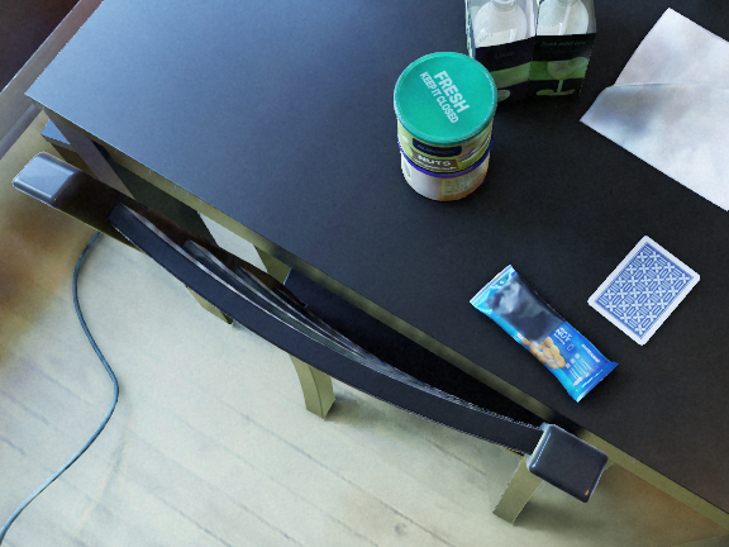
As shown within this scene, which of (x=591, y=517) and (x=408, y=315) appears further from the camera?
(x=591, y=517)

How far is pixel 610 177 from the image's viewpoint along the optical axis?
0.865 meters

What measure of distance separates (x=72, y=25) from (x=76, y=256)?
465 mm

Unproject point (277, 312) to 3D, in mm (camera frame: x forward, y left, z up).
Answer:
(736, 71, -31)

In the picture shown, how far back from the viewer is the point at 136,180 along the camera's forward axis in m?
1.093

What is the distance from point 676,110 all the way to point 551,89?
0.124 m

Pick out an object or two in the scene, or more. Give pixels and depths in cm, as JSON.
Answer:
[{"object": "blue playing card", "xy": [634, 296], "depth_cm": 82.1}, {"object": "snack packet", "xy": [542, 328], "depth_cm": 80.6}, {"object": "white paper napkin", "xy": [665, 112], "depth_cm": 87.9}, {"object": "cable", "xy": [90, 441], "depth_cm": 152.2}, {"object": "black wooden chair", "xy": [473, 410], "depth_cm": 56.8}, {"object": "can", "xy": [427, 190], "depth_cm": 85.3}]

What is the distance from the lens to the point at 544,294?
2.725 ft

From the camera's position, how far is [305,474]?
60.17 inches

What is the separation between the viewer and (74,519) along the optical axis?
1535 millimetres

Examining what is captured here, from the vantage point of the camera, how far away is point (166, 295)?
1.660 m

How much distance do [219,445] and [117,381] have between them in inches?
8.54

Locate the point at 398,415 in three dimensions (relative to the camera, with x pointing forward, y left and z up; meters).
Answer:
(1.549, -0.058, -0.244)

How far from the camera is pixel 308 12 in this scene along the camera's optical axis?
3.129 feet

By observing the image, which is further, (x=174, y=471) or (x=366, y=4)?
(x=174, y=471)

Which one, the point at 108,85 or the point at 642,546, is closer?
the point at 108,85

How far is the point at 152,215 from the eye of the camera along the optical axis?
0.691 meters

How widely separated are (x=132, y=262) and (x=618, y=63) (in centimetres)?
105.9
